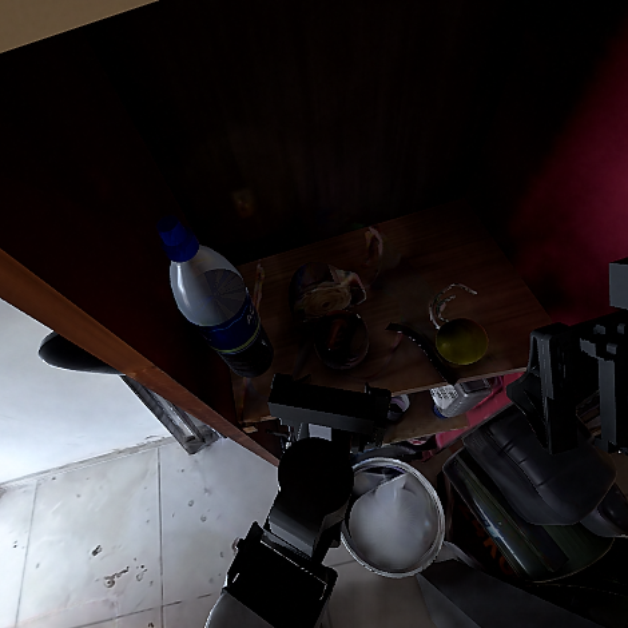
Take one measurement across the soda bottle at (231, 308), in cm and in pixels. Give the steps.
Physical size ~ 7.0 cm
Endpoints: (195, 327), (251, 299)
Size in the image = sqrt((251 - 195)**2 + (327 - 299)**2) = 63 px
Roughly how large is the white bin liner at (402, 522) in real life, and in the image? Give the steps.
Physical size ~ 24.9 cm
Endpoints: (355, 546), (435, 506)
Size in the image = sqrt((435 - 355)**2 + (546 - 506)**2) = 89 px
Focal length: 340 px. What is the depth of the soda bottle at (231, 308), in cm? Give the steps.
Distance = focal length * physical size / size in the image = 340 * 7.0 / 63 = 37.8 cm
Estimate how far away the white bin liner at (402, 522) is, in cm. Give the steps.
Distance = focal length * physical size / size in the image = 340 * 24.9 / 89 = 95.1 cm
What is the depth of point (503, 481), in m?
0.842
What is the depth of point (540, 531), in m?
0.820
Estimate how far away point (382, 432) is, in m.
0.374
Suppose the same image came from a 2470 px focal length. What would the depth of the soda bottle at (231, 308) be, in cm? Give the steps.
Distance = focal length * physical size / size in the image = 2470 * 7.0 / 63 = 274.4 cm
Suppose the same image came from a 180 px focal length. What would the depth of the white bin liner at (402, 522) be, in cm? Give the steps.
Distance = focal length * physical size / size in the image = 180 * 24.9 / 89 = 50.4 cm
